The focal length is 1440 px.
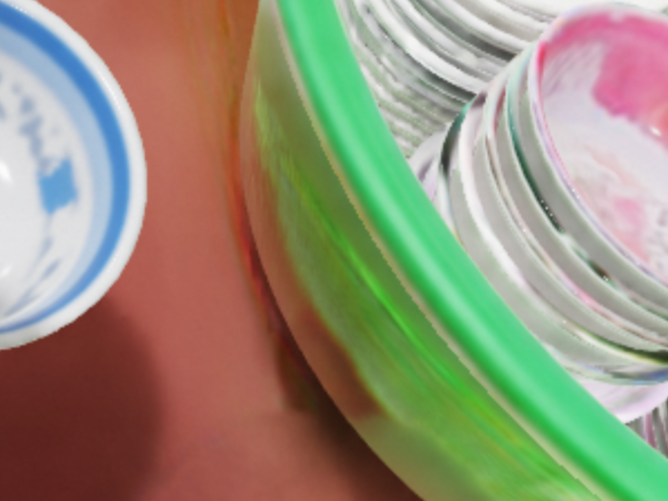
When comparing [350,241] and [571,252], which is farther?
[350,241]

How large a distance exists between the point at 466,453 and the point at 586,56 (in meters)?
0.103

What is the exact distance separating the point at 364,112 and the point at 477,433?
9.0cm

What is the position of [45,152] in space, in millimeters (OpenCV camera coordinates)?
(-65, -22, 320)

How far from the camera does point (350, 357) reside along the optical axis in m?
0.385

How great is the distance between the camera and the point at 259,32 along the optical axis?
15.78 inches

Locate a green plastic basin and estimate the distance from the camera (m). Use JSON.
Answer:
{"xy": [319, 223], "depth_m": 0.364}

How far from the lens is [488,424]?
0.340 metres

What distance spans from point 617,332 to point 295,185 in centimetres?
9.0

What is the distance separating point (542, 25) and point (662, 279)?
0.086 metres

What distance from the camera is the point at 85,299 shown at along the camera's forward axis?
286 mm

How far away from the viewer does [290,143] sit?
36.9 cm

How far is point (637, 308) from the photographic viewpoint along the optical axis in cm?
32.5

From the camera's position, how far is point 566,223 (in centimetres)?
32.8

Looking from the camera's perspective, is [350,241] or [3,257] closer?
[3,257]

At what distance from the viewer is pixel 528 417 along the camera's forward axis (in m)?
0.295

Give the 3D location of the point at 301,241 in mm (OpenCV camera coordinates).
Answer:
(-9, -2, 383)
